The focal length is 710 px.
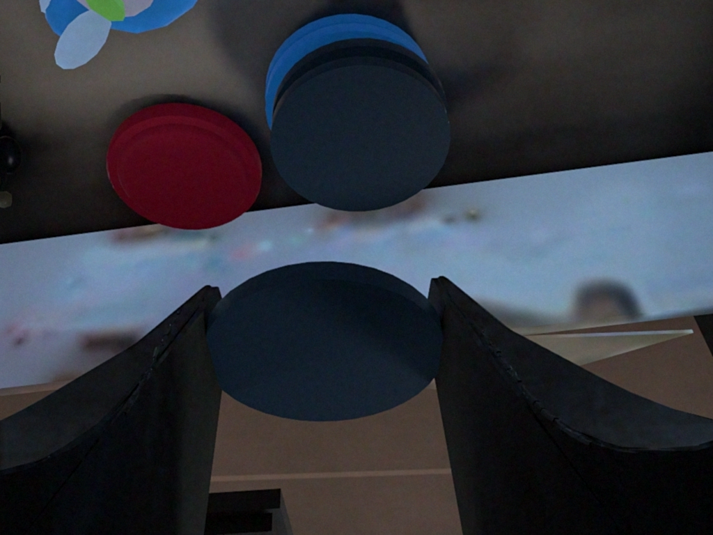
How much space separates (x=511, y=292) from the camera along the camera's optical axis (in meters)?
0.195

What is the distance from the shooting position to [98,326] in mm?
206

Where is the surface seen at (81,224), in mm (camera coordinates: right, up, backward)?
(-90, 14, -232)

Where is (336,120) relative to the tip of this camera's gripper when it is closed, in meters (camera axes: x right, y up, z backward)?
(0.002, 0.037, -0.031)

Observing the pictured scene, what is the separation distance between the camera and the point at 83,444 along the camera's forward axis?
74 millimetres

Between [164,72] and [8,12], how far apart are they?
0.040m

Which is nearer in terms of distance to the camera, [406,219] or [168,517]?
[168,517]

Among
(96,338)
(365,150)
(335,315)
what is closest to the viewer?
(335,315)

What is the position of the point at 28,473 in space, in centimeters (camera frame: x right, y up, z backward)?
(-2.9, -1.8, -6.2)

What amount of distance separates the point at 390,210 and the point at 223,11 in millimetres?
78

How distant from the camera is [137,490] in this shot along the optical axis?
0.090m

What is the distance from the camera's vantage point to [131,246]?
227mm

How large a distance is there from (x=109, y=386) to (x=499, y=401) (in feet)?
0.166

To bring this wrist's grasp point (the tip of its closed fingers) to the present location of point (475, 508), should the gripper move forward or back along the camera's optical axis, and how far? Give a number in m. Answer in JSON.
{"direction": "back", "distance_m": 0.028}

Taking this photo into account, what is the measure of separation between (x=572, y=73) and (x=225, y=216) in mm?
111

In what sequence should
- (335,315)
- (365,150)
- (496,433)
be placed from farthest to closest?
(365,150)
(335,315)
(496,433)

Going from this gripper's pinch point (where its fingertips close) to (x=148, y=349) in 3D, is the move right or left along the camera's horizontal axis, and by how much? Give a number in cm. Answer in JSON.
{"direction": "left", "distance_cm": 2.4}

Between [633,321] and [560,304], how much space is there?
19 millimetres

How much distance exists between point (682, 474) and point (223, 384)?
104 mm

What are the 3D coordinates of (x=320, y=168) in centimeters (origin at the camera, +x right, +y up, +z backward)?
(-0.9, 2.6, -18.4)

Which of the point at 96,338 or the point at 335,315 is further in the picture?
the point at 96,338

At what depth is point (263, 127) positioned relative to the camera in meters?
0.207

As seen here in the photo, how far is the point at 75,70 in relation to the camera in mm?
191

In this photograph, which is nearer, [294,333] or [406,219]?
[294,333]

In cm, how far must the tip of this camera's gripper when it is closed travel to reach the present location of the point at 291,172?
5.1

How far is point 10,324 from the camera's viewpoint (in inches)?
8.32

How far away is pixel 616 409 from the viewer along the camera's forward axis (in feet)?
0.252
